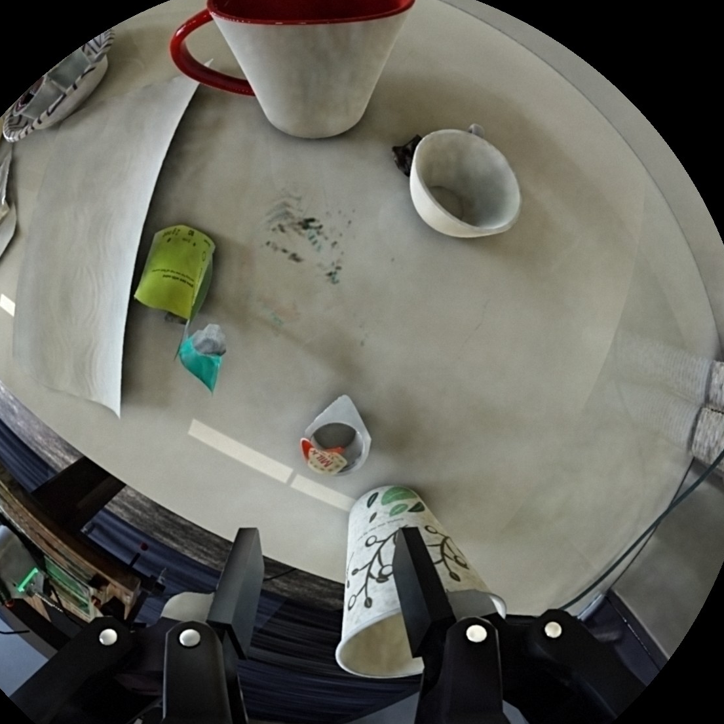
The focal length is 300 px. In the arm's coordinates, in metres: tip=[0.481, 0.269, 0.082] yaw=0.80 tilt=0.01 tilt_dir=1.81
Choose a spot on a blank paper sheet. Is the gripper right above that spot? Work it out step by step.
Blank paper sheet: at (88, 196)
Where the gripper would land: (325, 453)
Gap right in the picture ≈ -0.188 m
Gap up in the picture ≈ 0.188 m
Picture right, in the arm's axes = (cos(yaw), sin(yaw)) = (cos(0.80), sin(0.80)) = (0.697, 0.717)
Picture up, in the arm's axes = (-sin(yaw), cos(yaw)) = (-0.717, 0.697)
Move = gap right * picture right + gap up * picture up = -0.188 * (0.697, 0.717) + 0.188 * (-0.717, 0.697) = (-0.266, -0.004) m
Goal = tip + move = (0.481, 0.269) + (-0.266, -0.004) = (0.215, 0.265) m
Distance to move = sqrt((-0.266)^2 + (-0.004)^2) = 0.266 m
Lined up (within 0.02 m)? 0.266 >= 0.02, so no
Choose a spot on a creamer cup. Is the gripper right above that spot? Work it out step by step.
Creamer cup: at (344, 445)
Where the gripper would land: (325, 453)
Gap right in the picture ≈ 0.013 m
Gap up in the picture ≈ -0.011 m, ignoring height (the point only appears above the landing spot because of the viewpoint)
Picture right, in the arm's axes = (cos(yaw), sin(yaw)) = (cos(0.80), sin(0.80)) = (0.697, 0.717)
Picture up, in the arm's axes = (-sin(yaw), cos(yaw)) = (-0.717, 0.697)
Move = gap right * picture right + gap up * picture up = 0.013 * (0.697, 0.717) + (-0.011) * (-0.717, 0.697) = (0.017, 0.002) m
Goal = tip + move = (0.481, 0.269) + (0.017, 0.002) = (0.498, 0.271) m
Distance to move = sqrt(0.017^2 + 0.002^2) = 0.017 m
Lined up (within 0.02 m)? 0.017 < 0.02, so yes
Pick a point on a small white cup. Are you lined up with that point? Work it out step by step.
Small white cup: at (459, 201)
Where the gripper would land: (325, 453)
Gap right in the picture ≈ 0.087 m
Gap up in the picture ≈ 0.157 m
Picture right, in the arm's axes = (cos(yaw), sin(yaw)) = (cos(0.80), sin(0.80)) = (0.697, 0.717)
Picture up, in the arm's axes = (-sin(yaw), cos(yaw)) = (-0.717, 0.697)
Move = gap right * picture right + gap up * picture up = 0.087 * (0.697, 0.717) + 0.157 * (-0.717, 0.697) = (-0.052, 0.172) m
Goal = tip + move = (0.481, 0.269) + (-0.052, 0.172) = (0.429, 0.441) m
Distance to move = sqrt((-0.052)^2 + 0.172^2) = 0.180 m
Lined up (within 0.02 m)? 0.180 >= 0.02, so no
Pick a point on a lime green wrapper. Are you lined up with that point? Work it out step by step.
Lime green wrapper: at (175, 247)
Where the gripper would land: (325, 453)
Gap right in the picture ≈ -0.092 m
Gap up in the picture ≈ 0.121 m
Picture right, in the arm's axes = (cos(yaw), sin(yaw)) = (cos(0.80), sin(0.80)) = (0.697, 0.717)
Picture up, in the arm's axes = (-sin(yaw), cos(yaw)) = (-0.717, 0.697)
Move = gap right * picture right + gap up * picture up = -0.092 * (0.697, 0.717) + 0.121 * (-0.717, 0.697) = (-0.151, 0.018) m
Goal = tip + move = (0.481, 0.269) + (-0.151, 0.018) = (0.330, 0.287) m
Distance to move = sqrt((-0.151)^2 + 0.018^2) = 0.152 m
Lined up (within 0.02 m)? 0.152 >= 0.02, so no
